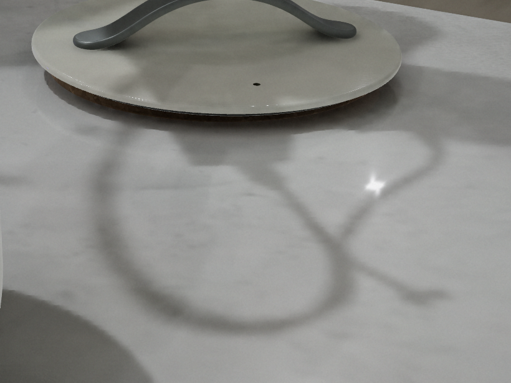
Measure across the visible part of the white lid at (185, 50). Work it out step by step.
True size: about 19.9 cm
Edges: (31, 50), (400, 50)
Size in pixels = 400 - 31 = 369 px
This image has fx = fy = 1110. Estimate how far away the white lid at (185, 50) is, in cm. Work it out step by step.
Distance from the camera = focal length * true size / size in pixels = 1110 * 19.9 / 369 = 59.9 cm
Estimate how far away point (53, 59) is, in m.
0.568
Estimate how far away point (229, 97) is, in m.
0.537
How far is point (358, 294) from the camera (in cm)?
39.7
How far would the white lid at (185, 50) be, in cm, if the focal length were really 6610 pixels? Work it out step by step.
Distance from the camera = focal length * true size / size in pixels = 6610 * 19.9 / 369 = 356.5 cm
